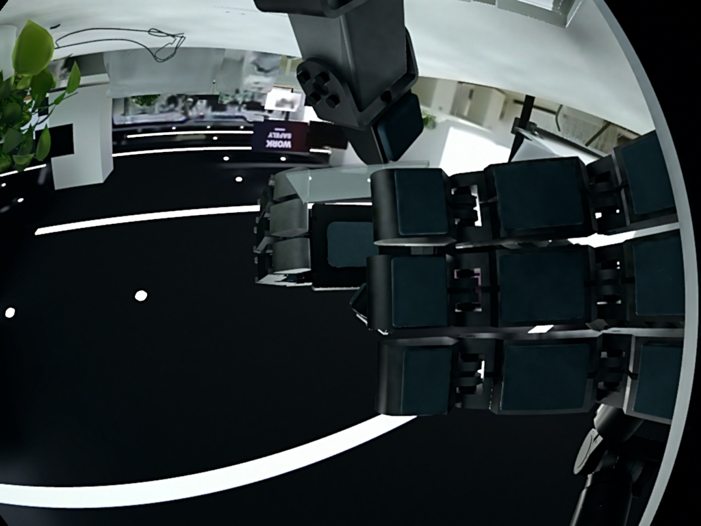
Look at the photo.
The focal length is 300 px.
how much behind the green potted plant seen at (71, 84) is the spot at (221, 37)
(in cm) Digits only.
34.2
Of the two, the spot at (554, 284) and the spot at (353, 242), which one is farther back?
spot at (353, 242)
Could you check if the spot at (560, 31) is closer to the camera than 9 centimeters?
No.
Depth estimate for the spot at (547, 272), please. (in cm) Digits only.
8.2
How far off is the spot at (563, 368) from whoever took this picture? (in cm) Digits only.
7.4
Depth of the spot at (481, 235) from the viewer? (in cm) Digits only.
9.8
